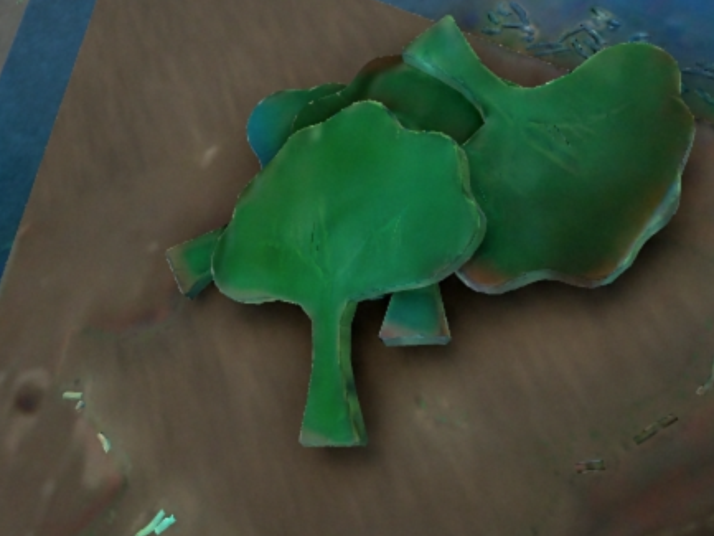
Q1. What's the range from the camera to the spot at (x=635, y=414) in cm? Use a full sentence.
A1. Along the camera's viewing axis, the spot at (x=635, y=414) is 13.4 centimetres out.

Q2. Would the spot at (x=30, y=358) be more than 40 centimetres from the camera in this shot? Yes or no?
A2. No

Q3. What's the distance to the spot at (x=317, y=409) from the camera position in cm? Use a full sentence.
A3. The estimated depth of the spot at (x=317, y=409) from the camera is 14.1 centimetres.

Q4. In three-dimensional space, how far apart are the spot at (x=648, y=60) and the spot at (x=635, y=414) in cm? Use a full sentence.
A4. The spot at (x=648, y=60) and the spot at (x=635, y=414) sit about 6.0 centimetres from each other.

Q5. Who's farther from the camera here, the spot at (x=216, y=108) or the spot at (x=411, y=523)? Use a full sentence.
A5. Checking the spot at (x=216, y=108) against the spot at (x=411, y=523), the farther from the camera turns out to be the spot at (x=216, y=108).

